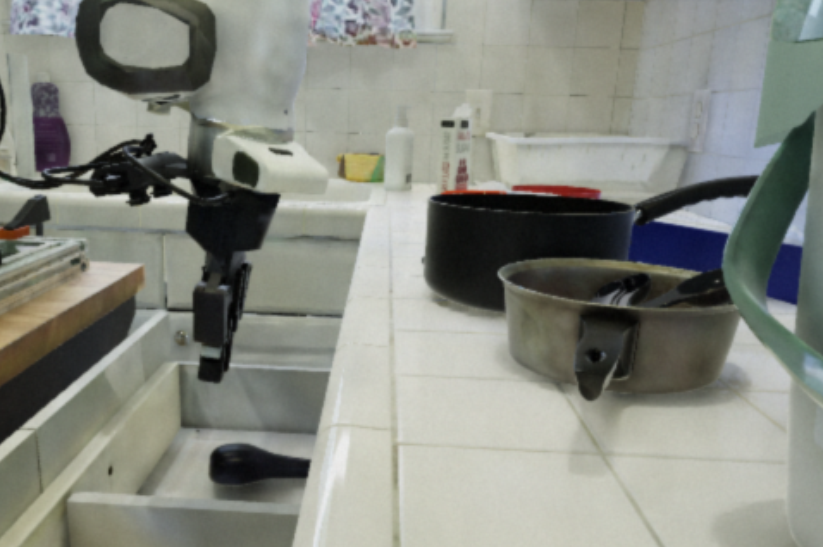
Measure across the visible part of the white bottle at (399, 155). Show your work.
Real span ≈ 18.9 cm
Endpoints: (397, 190), (402, 105)
Apparent span = √((402 − 397)² + (190 − 105)²) = 85 px
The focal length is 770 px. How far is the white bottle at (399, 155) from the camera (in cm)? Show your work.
Depth = focal length × real span / apparent span = 770 × 18.9 / 85 = 171.2 cm
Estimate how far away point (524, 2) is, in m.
1.874
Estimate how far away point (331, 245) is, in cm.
146.1
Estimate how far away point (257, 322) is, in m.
1.501
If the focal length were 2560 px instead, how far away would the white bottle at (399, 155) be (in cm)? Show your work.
Depth = focal length × real span / apparent span = 2560 × 18.9 / 85 = 569.2 cm
